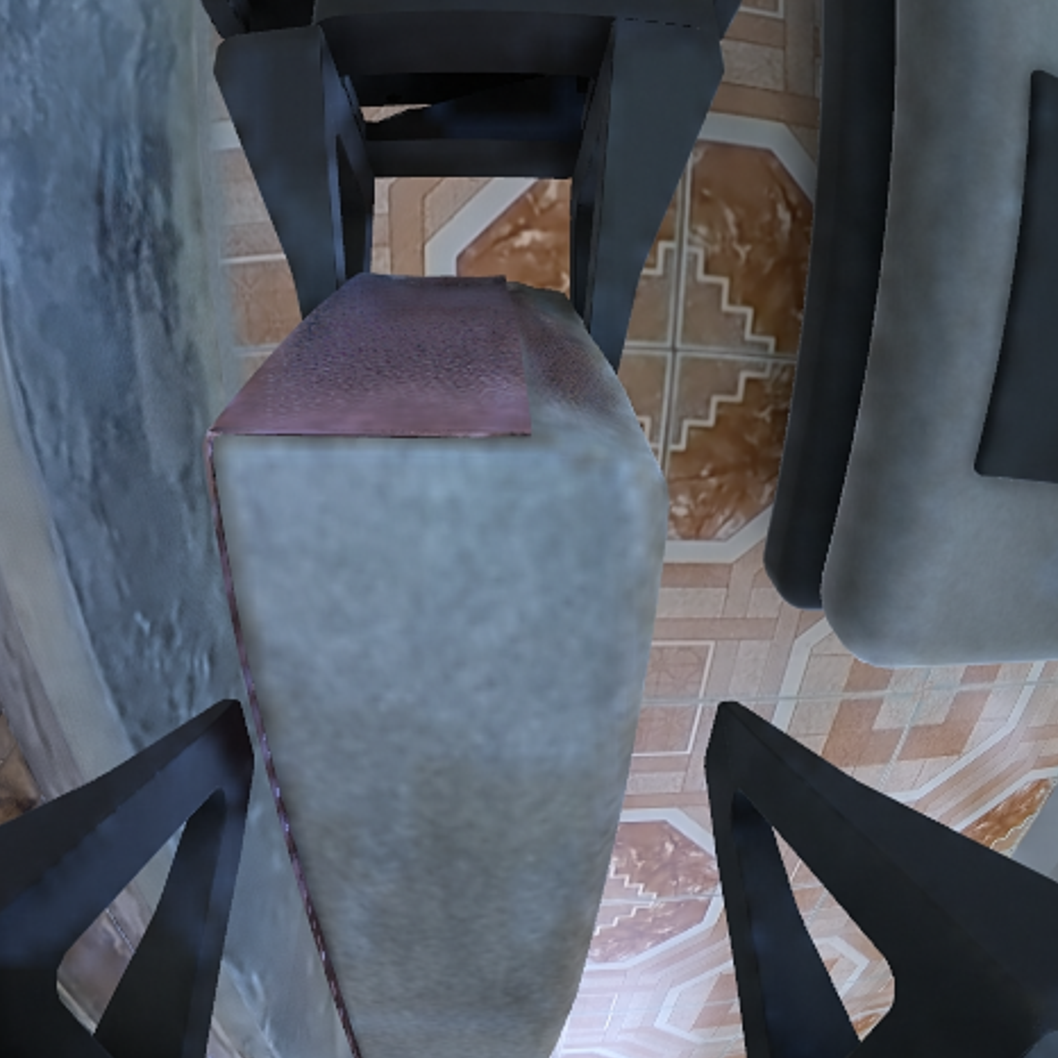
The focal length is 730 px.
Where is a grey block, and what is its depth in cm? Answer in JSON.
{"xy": [493, 430], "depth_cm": 6.5}
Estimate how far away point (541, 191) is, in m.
0.401
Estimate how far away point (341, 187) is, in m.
0.137
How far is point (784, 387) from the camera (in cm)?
46.3
